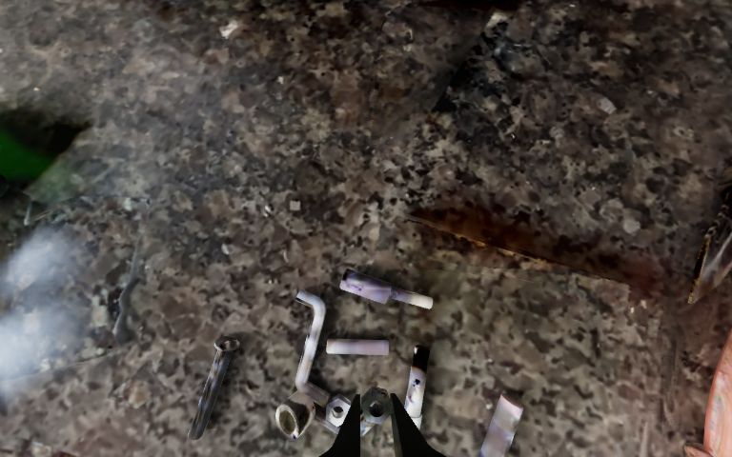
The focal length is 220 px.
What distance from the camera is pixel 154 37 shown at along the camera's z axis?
12.8cm

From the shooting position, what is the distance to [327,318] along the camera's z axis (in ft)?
0.386

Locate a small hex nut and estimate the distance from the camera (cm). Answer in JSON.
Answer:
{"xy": [371, 417], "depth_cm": 7.8}

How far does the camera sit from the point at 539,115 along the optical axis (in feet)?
0.409

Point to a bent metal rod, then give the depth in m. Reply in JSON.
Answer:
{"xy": [301, 383], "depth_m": 0.110}

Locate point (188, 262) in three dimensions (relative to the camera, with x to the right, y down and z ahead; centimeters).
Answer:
(-9.8, 1.9, 11.9)

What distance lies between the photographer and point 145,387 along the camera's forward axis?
0.115 metres

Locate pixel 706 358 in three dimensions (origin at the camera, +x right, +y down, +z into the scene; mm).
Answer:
(183, 70, 116)

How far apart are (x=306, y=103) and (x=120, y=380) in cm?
18.1

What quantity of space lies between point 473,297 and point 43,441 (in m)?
0.239

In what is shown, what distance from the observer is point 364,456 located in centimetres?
11.3

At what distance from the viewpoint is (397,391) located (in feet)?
0.378

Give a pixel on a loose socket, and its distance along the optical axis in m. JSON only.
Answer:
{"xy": [287, 423], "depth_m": 0.106}

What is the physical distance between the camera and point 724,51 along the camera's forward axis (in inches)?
5.01

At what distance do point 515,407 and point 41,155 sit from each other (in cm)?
28.8

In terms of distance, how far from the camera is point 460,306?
118 mm

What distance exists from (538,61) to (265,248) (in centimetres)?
19.1
